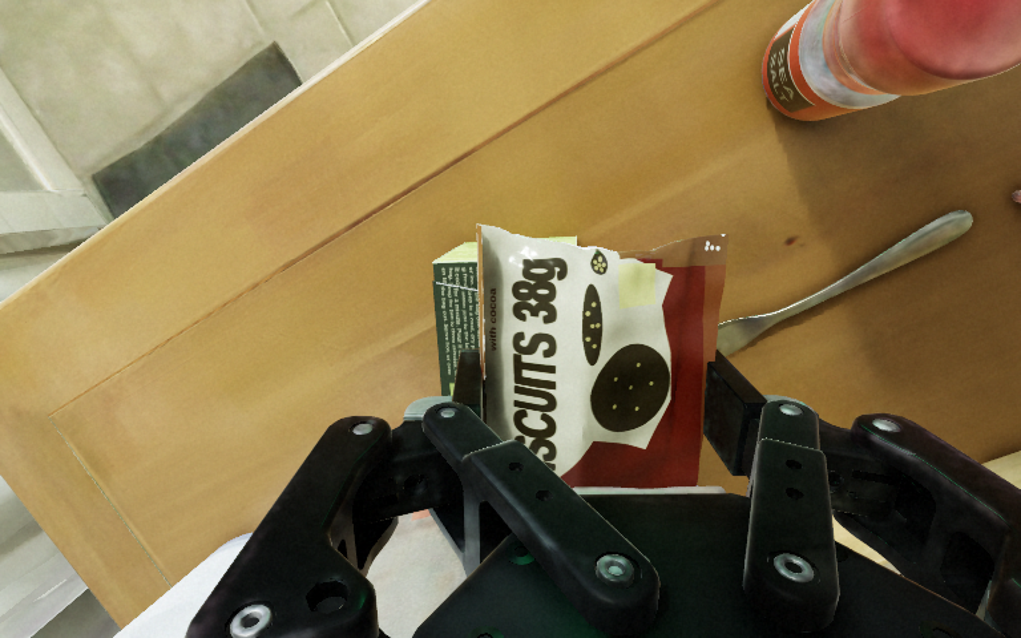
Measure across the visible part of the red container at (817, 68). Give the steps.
True size ~ 5.2 cm
Endpoints: (788, 19), (844, 114)
Size in pixels = sqrt((844 - 788)**2 + (114 - 19)**2) = 110 px
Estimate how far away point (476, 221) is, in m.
0.320
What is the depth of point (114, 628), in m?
0.835
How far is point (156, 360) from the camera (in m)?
0.379
